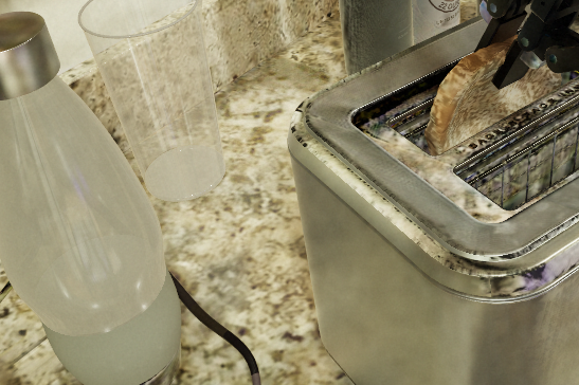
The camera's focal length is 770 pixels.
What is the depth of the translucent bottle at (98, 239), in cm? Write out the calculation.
Actual size: about 9.0 cm
Opposite edges: (5, 272), (158, 219)
Size in pixels = sqrt((158 - 5)^2 + (272 - 219)^2) = 162 px
Depth = focal length * actual size / size in pixels = 770 * 9.0 / 162 = 42.8 cm
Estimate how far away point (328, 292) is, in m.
0.47
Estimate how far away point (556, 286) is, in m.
0.33
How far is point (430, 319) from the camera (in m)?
0.36
